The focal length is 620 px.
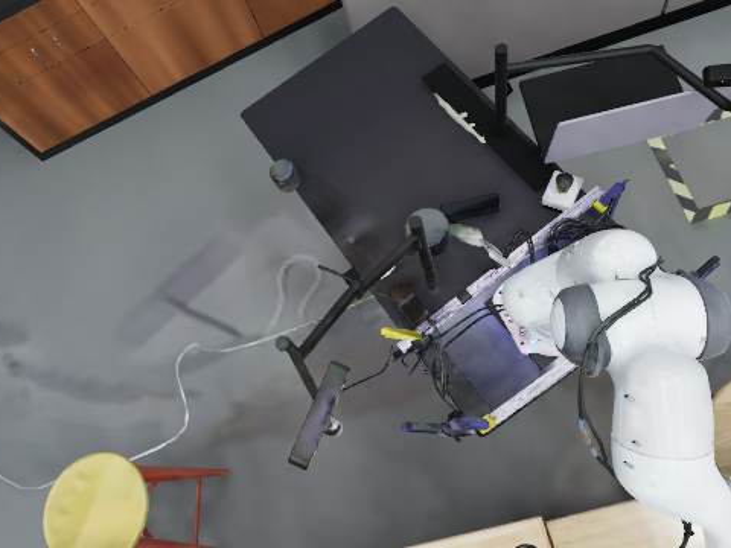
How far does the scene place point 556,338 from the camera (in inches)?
32.44

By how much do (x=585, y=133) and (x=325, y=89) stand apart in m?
0.77

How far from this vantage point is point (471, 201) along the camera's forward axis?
61.67 inches

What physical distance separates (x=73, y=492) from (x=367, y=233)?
3.832 feet

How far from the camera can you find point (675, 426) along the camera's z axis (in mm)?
712

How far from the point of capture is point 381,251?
1.62 meters

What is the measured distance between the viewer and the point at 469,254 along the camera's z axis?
1.58 m

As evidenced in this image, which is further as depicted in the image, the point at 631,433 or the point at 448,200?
the point at 448,200

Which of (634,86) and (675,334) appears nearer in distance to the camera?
(675,334)

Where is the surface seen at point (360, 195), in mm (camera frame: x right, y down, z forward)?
(-14, -213, 1692)

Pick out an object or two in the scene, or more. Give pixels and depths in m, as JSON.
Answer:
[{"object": "stool", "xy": [78, 510], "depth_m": 1.804}, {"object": "long black slab", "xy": [521, 162], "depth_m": 1.628}]

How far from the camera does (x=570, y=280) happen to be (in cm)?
95.3

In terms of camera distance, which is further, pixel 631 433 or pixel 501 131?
pixel 501 131

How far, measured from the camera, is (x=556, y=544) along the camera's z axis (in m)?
1.27

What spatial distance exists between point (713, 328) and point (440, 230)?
0.81 m

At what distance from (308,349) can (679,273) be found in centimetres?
63.5

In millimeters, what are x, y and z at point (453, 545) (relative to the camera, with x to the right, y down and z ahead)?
(182, 564, 1304)

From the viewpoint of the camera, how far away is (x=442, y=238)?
152.6 centimetres
